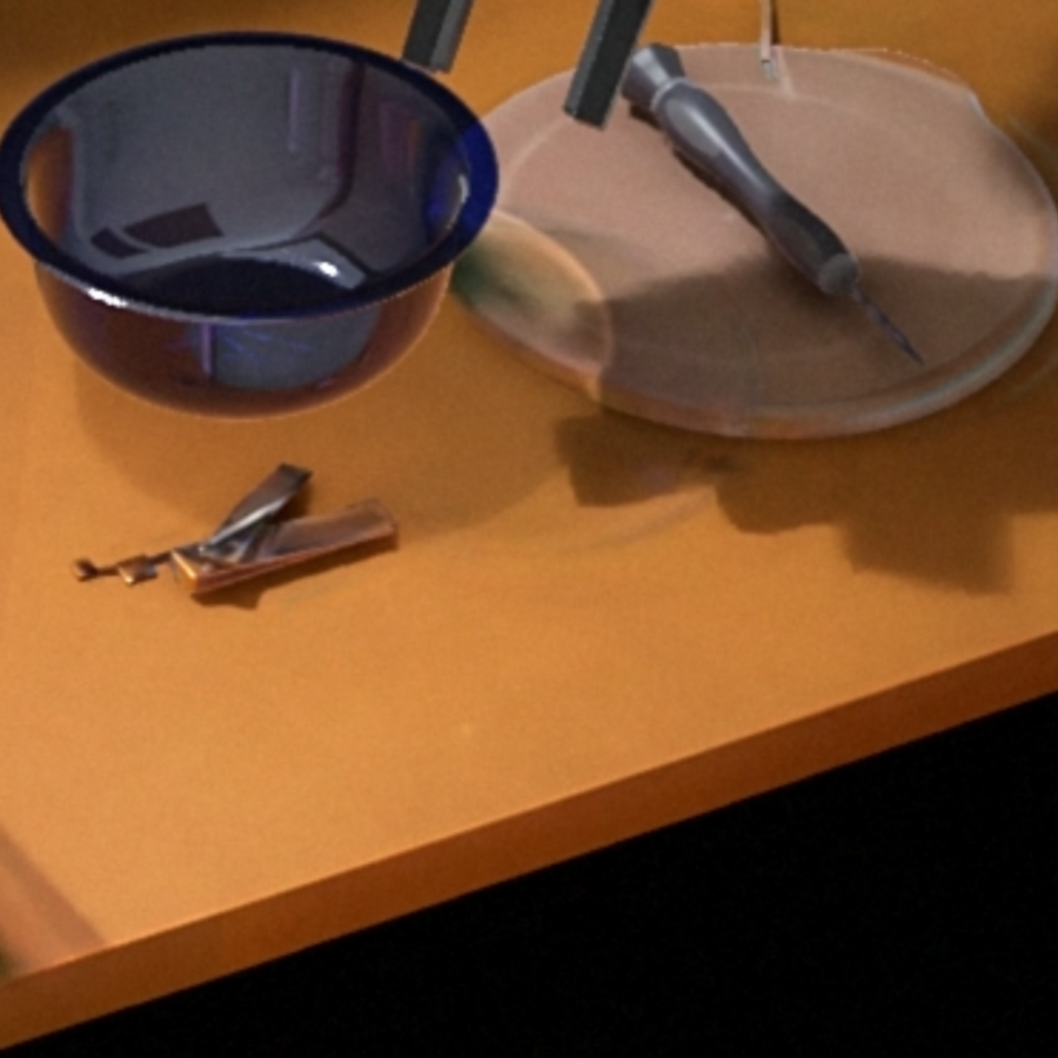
- What's the actual width across the blue translucent bowl?
1: 11 cm 2: 8 cm 3: 4 cm 4: 6 cm
- 1
